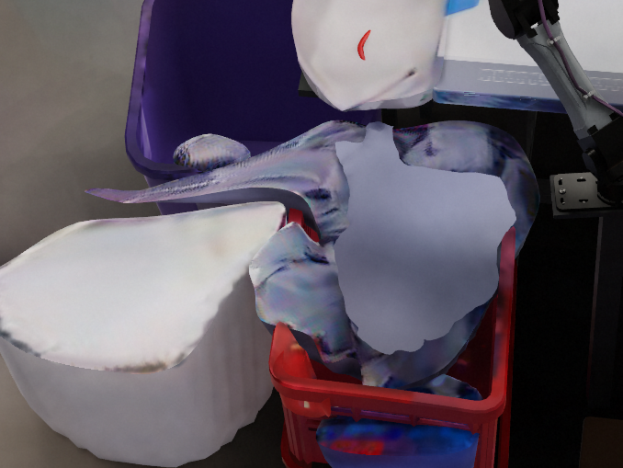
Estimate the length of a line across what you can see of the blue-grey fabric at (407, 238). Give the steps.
Physical size ≈ 27.8 cm
Edges: (338, 237), (501, 240)
Size in pixels = √((501 − 338)² + (240 − 237)²) = 163 px
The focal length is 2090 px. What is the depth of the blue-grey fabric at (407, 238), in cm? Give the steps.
Depth = focal length × physical size ÷ size in pixels = 2090 × 27.8 ÷ 163 = 356.5 cm
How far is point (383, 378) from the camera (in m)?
3.589
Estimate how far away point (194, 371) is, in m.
3.758
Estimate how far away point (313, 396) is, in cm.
350.5
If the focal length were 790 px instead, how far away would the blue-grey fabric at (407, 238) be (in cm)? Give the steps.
Depth = focal length × physical size ÷ size in pixels = 790 × 27.8 ÷ 163 = 134.7 cm
